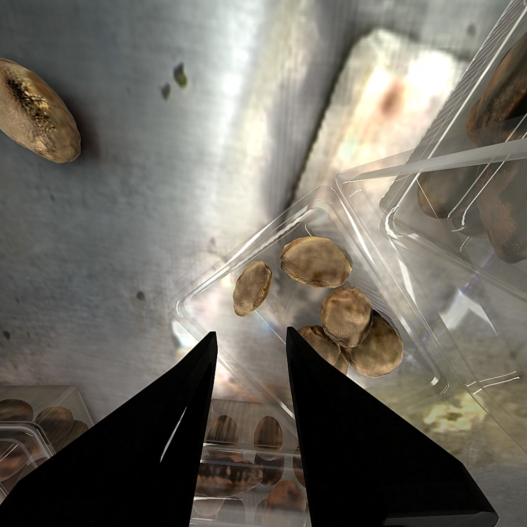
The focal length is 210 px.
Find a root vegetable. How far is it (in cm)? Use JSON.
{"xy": [254, 291], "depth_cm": 14.2}
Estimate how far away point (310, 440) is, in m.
0.079
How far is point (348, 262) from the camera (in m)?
0.132
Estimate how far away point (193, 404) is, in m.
0.089
